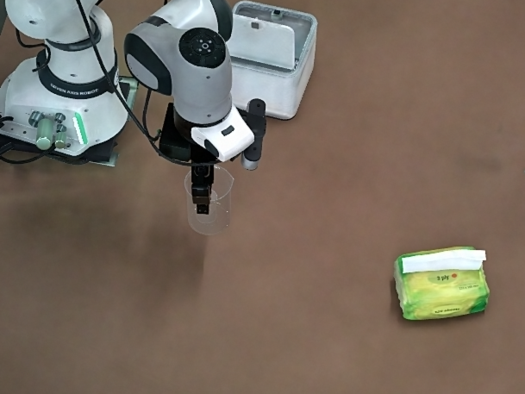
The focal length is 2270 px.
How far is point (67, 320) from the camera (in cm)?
358.4
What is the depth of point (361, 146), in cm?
382.0
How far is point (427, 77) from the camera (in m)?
3.92
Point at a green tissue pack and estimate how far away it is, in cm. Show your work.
Location: (464, 285)
Edges: (396, 290), (485, 275)
Span in the image = sqrt((485 - 396)^2 + (290 - 275)^2) = 90 px
Actual span ≈ 14.2 cm
Depth = focal length * actual span / span in the image = 2270 * 14.2 / 90 = 358.2 cm
